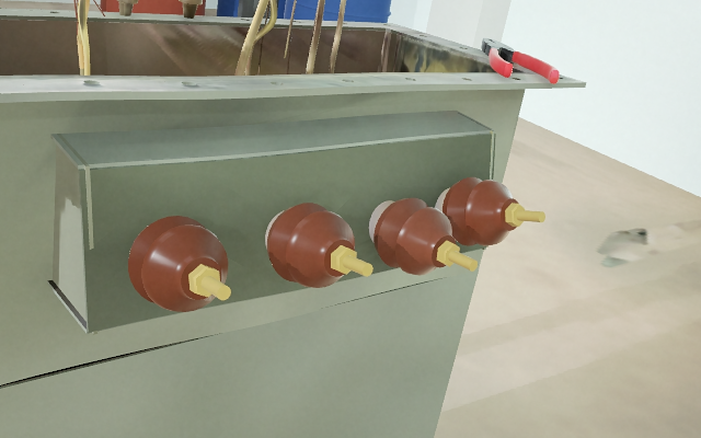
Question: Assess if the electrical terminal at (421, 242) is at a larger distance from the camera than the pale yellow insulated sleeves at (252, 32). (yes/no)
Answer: no

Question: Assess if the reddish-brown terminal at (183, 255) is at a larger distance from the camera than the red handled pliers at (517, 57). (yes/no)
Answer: no

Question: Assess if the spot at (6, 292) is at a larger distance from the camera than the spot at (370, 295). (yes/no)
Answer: no

